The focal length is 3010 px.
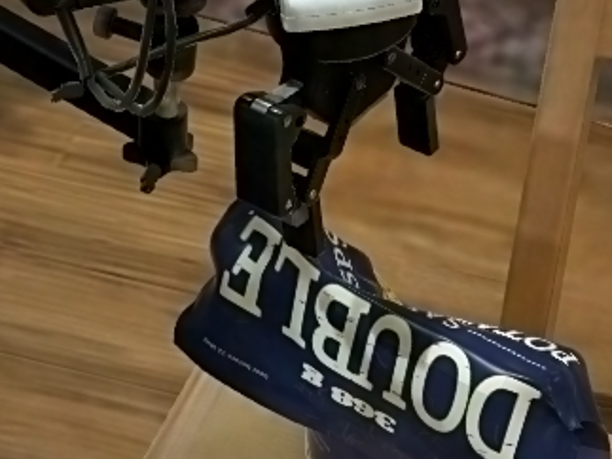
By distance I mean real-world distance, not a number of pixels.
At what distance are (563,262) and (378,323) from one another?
1.890 ft

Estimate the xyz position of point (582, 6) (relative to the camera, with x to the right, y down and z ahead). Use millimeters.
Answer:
(184, -148, 1997)

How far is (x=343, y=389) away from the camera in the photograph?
1590 millimetres

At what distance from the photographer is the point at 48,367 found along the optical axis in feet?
9.773

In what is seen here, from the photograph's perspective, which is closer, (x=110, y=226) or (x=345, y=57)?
(x=345, y=57)

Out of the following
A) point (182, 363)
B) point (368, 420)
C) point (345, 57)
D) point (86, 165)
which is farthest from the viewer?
point (86, 165)

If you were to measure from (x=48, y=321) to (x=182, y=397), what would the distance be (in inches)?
49.16

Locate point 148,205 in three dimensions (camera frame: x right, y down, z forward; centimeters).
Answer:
(-16.6, -2.5, 318.8)

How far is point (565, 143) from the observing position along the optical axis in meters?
2.042

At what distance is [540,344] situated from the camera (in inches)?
61.24

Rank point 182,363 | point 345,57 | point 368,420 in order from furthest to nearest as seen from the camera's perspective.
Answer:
point 182,363
point 368,420
point 345,57

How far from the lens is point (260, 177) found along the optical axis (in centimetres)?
142.9

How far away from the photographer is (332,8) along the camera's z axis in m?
1.329

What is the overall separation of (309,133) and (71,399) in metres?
1.528

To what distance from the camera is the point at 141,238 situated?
3145 millimetres

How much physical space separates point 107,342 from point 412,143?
4.940 feet

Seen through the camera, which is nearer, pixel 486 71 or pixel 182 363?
pixel 182 363

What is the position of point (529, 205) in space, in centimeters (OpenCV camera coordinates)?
(15.4, -1.6, 207.1)

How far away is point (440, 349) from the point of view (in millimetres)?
1539

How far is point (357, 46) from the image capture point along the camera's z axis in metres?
1.408

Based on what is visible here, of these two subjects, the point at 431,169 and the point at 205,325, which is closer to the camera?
the point at 205,325

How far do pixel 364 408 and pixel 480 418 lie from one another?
0.077 meters

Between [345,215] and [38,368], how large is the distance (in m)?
0.407
